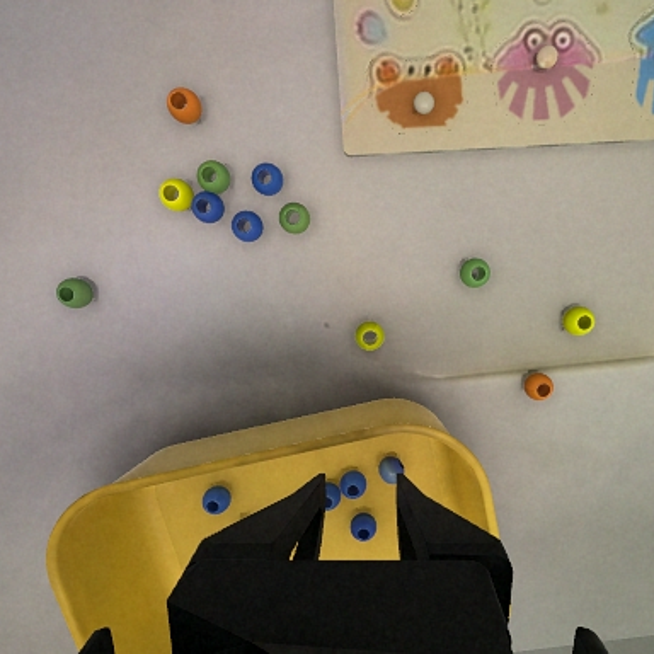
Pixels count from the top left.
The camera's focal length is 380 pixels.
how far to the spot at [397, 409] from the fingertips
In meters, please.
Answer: 0.07 m
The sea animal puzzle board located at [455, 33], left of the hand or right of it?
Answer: right
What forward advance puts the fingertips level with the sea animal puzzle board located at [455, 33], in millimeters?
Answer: 110 mm
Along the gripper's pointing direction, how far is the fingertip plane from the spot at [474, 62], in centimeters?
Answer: 11 cm
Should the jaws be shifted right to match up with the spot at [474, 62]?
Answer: yes
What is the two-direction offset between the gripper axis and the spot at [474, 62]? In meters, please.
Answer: right by 0.07 m, up by 0.21 m
